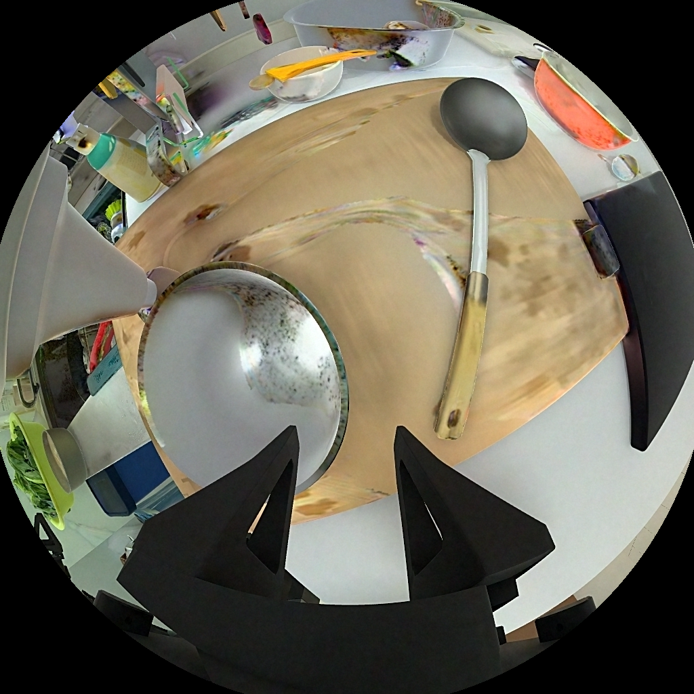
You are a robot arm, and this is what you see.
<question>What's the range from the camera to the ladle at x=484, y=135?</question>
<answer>16.9 cm</answer>
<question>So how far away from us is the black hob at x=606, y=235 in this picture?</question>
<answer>15.1 cm</answer>
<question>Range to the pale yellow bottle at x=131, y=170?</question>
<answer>17.1 cm</answer>
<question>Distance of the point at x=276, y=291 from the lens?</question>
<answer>17.6 cm</answer>
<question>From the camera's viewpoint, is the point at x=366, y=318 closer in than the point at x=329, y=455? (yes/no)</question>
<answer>No</answer>
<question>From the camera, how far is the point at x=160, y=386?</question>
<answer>15.9 cm</answer>
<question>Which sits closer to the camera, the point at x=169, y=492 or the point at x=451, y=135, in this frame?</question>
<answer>The point at x=451, y=135</answer>
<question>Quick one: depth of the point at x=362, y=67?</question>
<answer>18.9 cm</answer>
